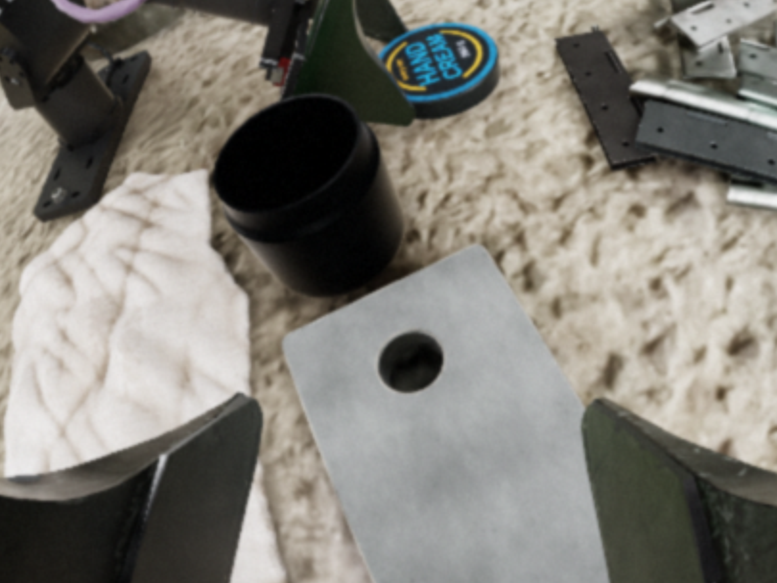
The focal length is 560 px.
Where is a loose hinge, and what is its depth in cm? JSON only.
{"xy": [683, 96], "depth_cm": 30.1}
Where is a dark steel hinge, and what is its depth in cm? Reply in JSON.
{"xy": [614, 114], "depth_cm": 31.2}
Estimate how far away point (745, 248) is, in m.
0.252
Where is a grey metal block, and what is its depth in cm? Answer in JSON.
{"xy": [453, 570], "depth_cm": 18.9}
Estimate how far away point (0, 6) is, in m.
0.311
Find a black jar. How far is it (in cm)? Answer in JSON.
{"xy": [290, 173], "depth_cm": 31.9}
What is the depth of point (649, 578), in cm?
8.8
